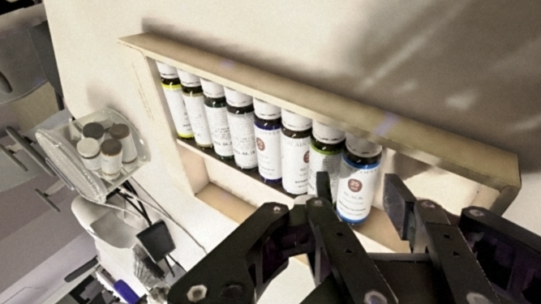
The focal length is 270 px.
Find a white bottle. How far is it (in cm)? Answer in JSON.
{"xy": [358, 194], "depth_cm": 17.2}
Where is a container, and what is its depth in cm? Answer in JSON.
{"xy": [119, 141], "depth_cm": 35.7}
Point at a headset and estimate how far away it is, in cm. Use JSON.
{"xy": [93, 215], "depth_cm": 59.8}
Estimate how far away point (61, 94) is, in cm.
140.0
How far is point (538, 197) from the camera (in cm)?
14.1
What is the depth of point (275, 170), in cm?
21.1
